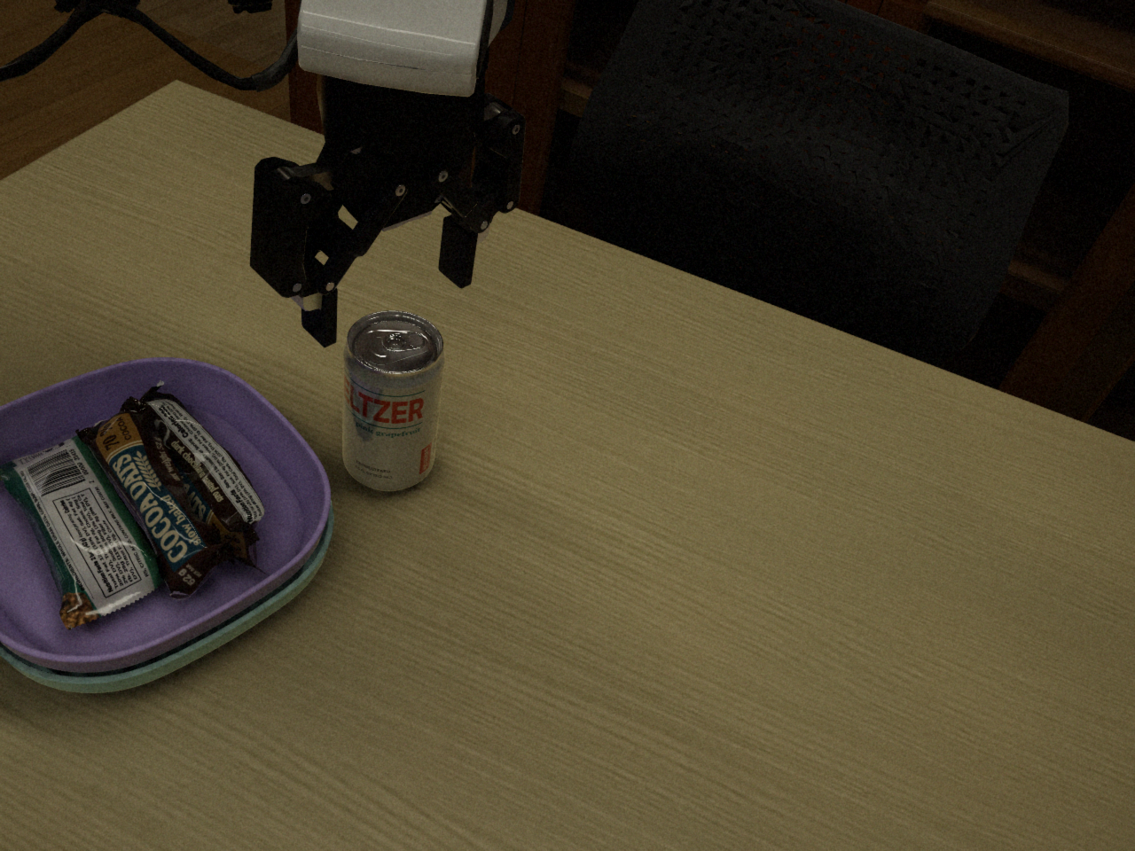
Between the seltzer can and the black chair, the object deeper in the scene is the black chair.
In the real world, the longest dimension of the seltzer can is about 111 mm.
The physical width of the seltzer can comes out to 56 mm.
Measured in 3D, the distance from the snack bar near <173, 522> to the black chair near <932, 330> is 747 mm.
